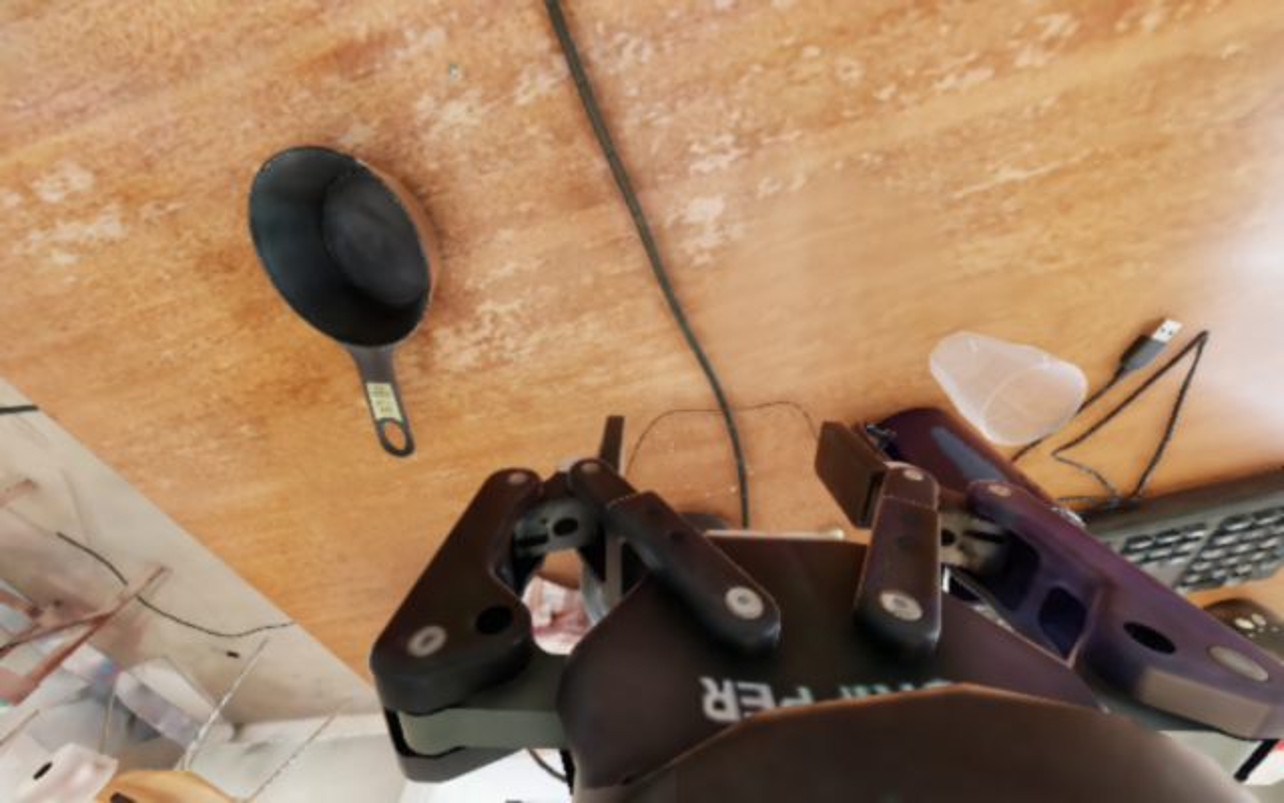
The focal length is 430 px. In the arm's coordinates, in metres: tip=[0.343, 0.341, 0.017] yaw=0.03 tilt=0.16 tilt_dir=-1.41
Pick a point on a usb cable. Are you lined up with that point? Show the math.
Usb cable: pixel (1188, 348)
Where the gripper would land: (689, 330)
Gap right in the picture ≈ 0.320 m
Gap up in the picture ≈ -0.007 m
Picture right, in the arm's axes = (cos(yaw), sin(yaw)) = (cos(0.03), sin(0.03)) = (1.000, 0.030)
Picture up, in the arm's axes = (-sin(yaw), cos(yaw)) = (-0.030, 1.000)
Move = gap right × picture right + gap up × picture up = 0.320 × (1.000, 0.030) + (-0.007) × (-0.030, 1.000) = (0.320, 0.003) m
Target = tip + move = (0.343, 0.341) + (0.320, 0.003) = (0.663, 0.344) m
Length of the move = √(0.320² + 0.003²) = 0.320 m
Lined up (within 0.02 m)? 0.320 ≥ 0.02, so no
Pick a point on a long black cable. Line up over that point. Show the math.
Long black cable: pixel (586, 95)
Where the gripper would land: (689, 330)
Gap right in the picture ≈ -0.058 m
Gap up in the picture ≈ 0.116 m
Picture right, in the arm's axes = (cos(yaw), sin(yaw)) = (cos(0.03), sin(0.03)) = (1.000, 0.030)
Picture up, in the arm's axes = (-sin(yaw), cos(yaw)) = (-0.030, 1.000)
Move = gap right × picture right + gap up × picture up = -0.058 × (1.000, 0.030) + 0.116 × (-0.030, 1.000) = (-0.061, 0.114) m
Target = tip + move = (0.343, 0.341) + (-0.061, 0.114) = (0.282, 0.455) m
Length of the move = √((-0.061)² + 0.114²) = 0.129 m
Lined up to begin with (within 0.02 m)? 0.129 ≥ 0.02, so no
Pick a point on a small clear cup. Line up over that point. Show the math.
Small clear cup: pixel (1018, 386)
Where the gripper would land: (689, 330)
Gap right in the picture ≈ 0.192 m
Gap up in the picture ≈ -0.020 m
Picture right, in the arm's axes = (cos(yaw), sin(yaw)) = (cos(0.03), sin(0.03)) = (1.000, 0.030)
Picture up, in the arm's axes = (-sin(yaw), cos(yaw)) = (-0.030, 1.000)
Move = gap right × picture right + gap up × picture up = 0.192 × (1.000, 0.030) + (-0.020) × (-0.030, 1.000) = (0.193, -0.014) m
Target = tip + move = (0.343, 0.341) + (0.193, -0.014) = (0.536, 0.327) m
Length of the move = √(0.193² + (-0.014)²) = 0.194 m
Lined up to begin with (within 0.02 m)? 0.194 ≥ 0.02, so no
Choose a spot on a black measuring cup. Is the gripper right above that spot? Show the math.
Black measuring cup: pixel (334, 233)
Where the gripper would land: (689, 330)
Gap right in the picture ≈ -0.200 m
Gap up in the picture ≈ 0.051 m
Picture right, in the arm's axes = (cos(yaw), sin(yaw)) = (cos(0.03), sin(0.03)) = (1.000, 0.030)
Picture up, in the arm's axes = (-sin(yaw), cos(yaw)) = (-0.030, 1.000)
Move = gap right × picture right + gap up × picture up = -0.200 × (1.000, 0.030) + 0.051 × (-0.030, 1.000) = (-0.202, 0.045) m
Target = tip + move = (0.343, 0.341) + (-0.202, 0.045) = (0.141, 0.386) m
Length of the move = √((-0.202)² + 0.045²) = 0.207 m
Lined up (within 0.02 m)? 0.207 ≥ 0.02, so no
